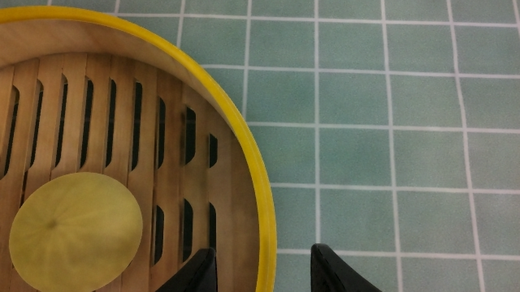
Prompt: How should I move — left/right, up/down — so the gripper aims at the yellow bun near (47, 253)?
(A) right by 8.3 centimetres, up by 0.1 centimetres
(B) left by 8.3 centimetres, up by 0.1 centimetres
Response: B

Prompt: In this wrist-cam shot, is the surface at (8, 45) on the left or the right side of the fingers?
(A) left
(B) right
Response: A

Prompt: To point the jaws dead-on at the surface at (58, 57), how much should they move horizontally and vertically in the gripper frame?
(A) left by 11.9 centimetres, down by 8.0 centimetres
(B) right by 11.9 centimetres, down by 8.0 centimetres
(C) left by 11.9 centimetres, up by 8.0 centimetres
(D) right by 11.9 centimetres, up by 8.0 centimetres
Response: C

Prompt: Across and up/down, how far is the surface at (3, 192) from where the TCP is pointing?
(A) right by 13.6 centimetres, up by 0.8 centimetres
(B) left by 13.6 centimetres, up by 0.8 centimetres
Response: B

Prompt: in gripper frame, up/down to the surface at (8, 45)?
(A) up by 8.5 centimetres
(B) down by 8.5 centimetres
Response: A

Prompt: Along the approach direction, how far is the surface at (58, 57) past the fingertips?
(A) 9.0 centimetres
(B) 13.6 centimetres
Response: A

